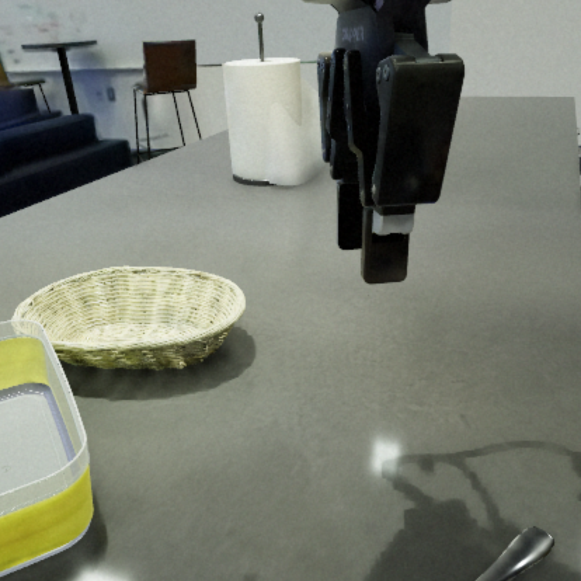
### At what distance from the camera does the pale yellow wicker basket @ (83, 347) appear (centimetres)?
Approximately 52.4 centimetres.

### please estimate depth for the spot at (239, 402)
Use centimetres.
It's about 52.0 centimetres away.

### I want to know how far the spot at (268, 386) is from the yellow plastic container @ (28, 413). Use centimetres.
Just about 21.2 centimetres.

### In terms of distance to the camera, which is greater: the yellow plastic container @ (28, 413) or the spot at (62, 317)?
The spot at (62, 317) is deeper.

